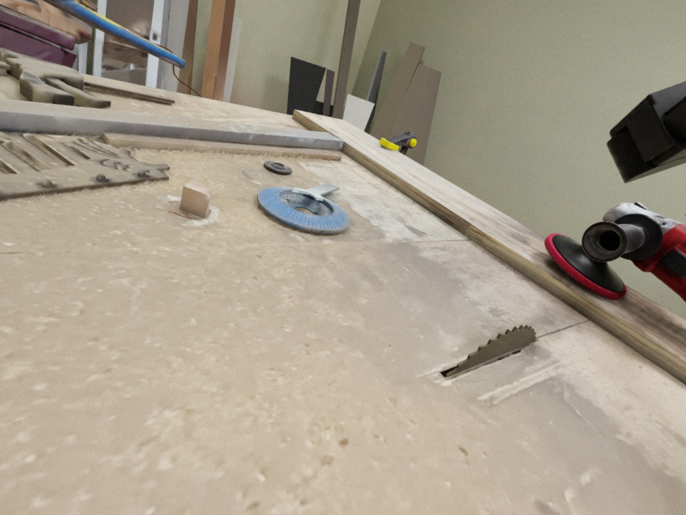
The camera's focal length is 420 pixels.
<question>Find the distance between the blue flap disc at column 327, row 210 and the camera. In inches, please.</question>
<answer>about 19.7in</answer>
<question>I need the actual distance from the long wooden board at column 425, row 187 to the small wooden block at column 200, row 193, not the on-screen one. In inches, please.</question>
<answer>about 16.0in</answer>
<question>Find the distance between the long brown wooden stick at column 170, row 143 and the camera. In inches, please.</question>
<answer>about 20.5in</answer>
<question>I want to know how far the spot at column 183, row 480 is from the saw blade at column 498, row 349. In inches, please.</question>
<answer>about 10.0in</answer>
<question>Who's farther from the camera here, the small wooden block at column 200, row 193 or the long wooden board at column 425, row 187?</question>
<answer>the long wooden board</answer>
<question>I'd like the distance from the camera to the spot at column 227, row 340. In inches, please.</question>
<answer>about 10.5in</answer>
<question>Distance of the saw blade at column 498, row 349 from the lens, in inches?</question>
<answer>about 13.5in</answer>
